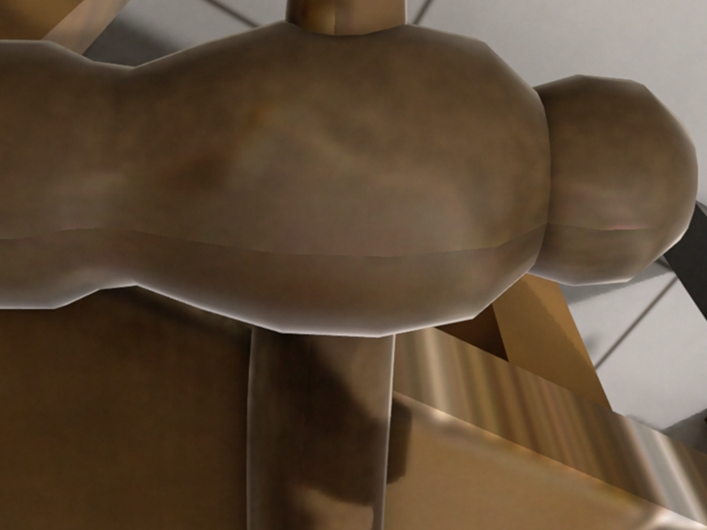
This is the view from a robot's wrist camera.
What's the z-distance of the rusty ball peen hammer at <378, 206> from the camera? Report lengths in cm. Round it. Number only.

7

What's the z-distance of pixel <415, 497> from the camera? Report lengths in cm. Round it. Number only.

13

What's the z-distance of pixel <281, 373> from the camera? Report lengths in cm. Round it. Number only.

10

